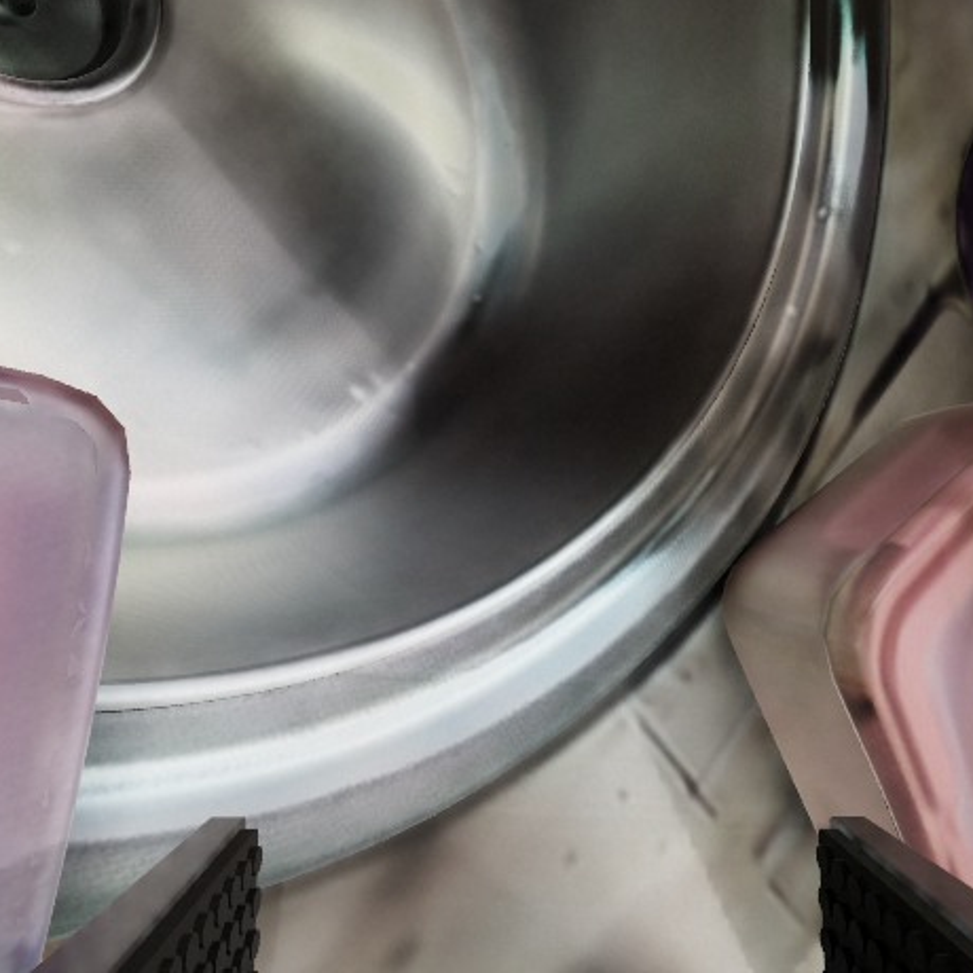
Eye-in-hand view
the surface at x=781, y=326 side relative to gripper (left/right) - Right.
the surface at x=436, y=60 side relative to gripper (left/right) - Left.
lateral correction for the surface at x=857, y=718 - 8.6 cm right.
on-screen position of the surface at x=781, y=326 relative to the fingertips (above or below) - Above.
